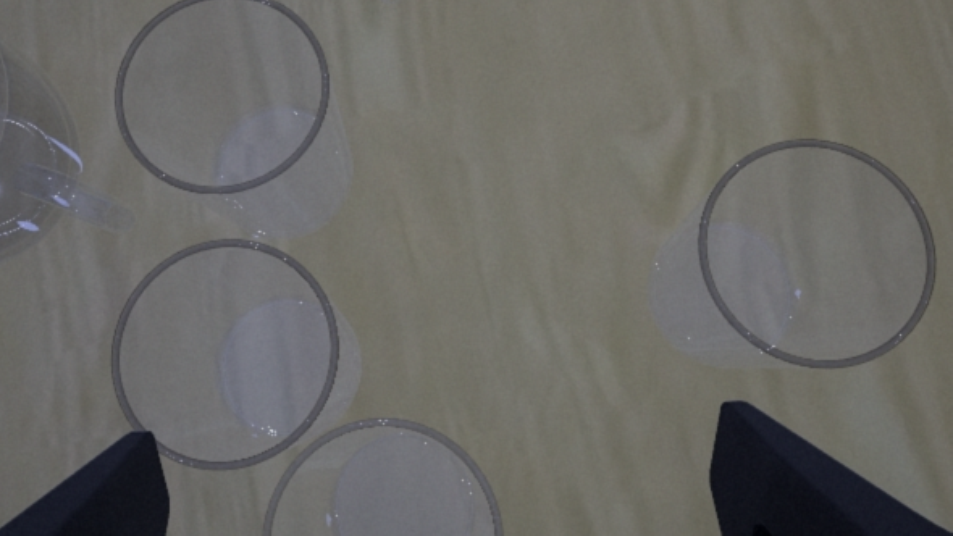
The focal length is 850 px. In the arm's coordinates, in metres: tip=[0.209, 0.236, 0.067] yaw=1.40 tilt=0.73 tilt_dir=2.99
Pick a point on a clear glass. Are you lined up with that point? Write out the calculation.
Clear glass: pixel (852, 278)
Spot straight below the gripper: (451, 426)
Gap right in the image ~ 0.111 m
Gap up in the image ~ 0.037 m
Image right, in the arm's axes = (cos(yaw), sin(yaw)) = (cos(1.40), sin(1.40)) = (0.170, 0.985)
Image up, in the arm's axes = (-sin(yaw), cos(yaw)) = (-0.985, 0.170)
Move = gap right * image right + gap up * image up = 0.111 * (0.170, 0.985) + 0.037 * (-0.985, 0.170) = (-0.018, 0.116) m
New position = tip + move = (0.209, 0.236) + (-0.018, 0.116) = (0.191, 0.352) m
Length of the move = sqrt((-0.018)**2 + 0.116**2) = 0.117 m
Lined up (within 0.02 m)? 0.117 >= 0.02, so no
